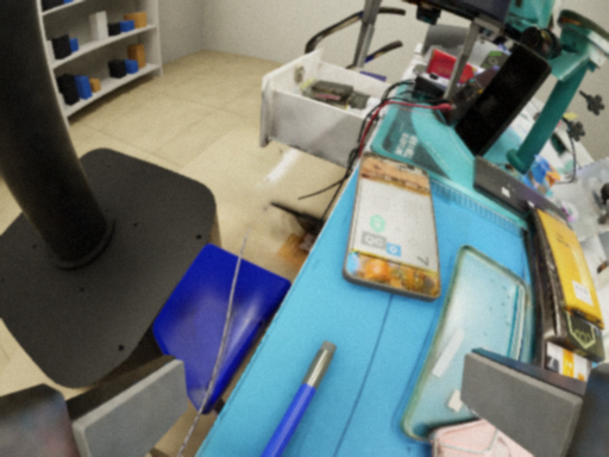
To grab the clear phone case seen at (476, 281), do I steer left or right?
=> right
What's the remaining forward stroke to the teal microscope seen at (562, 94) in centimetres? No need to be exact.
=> 12
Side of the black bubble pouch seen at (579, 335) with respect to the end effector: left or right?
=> right
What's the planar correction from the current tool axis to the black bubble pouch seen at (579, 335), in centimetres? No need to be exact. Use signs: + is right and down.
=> [+21, +3]
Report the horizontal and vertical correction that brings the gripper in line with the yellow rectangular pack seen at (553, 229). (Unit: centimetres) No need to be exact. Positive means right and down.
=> [+26, -7]
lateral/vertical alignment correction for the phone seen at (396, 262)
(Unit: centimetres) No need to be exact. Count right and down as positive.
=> [+6, -4]
